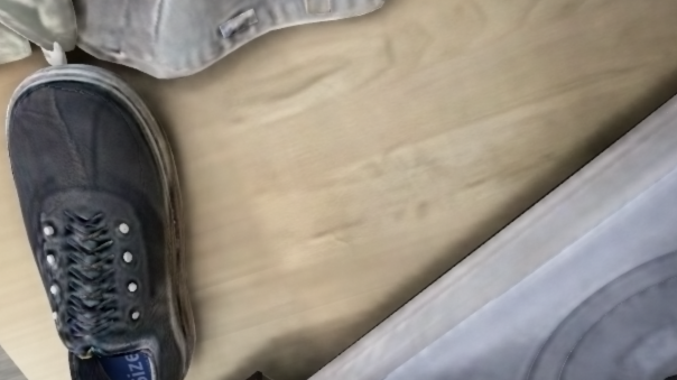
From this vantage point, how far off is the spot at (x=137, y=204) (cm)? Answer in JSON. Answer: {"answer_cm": 26.7}
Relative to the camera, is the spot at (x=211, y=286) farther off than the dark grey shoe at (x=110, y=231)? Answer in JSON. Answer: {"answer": true}
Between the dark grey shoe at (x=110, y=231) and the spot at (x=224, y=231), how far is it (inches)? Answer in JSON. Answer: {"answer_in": 3.3}
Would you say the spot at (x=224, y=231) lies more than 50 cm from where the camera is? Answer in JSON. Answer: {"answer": false}
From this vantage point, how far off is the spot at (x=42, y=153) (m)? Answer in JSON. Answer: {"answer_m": 0.248}
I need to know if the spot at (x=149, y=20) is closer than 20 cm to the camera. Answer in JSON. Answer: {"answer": false}
